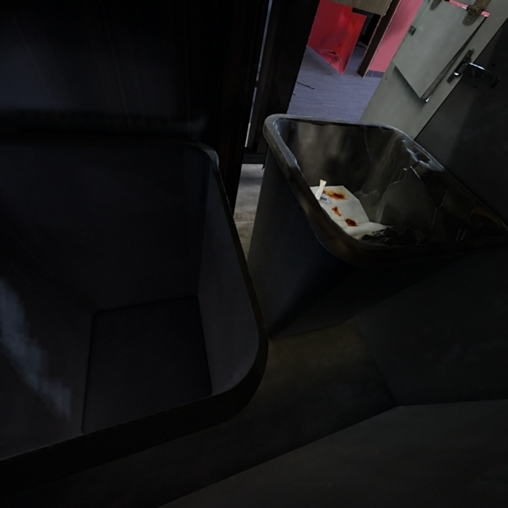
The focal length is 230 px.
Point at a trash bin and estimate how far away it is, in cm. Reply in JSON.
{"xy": [447, 220], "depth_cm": 47.2}
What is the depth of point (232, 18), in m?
0.314
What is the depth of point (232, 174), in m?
0.523
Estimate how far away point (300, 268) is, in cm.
44.8
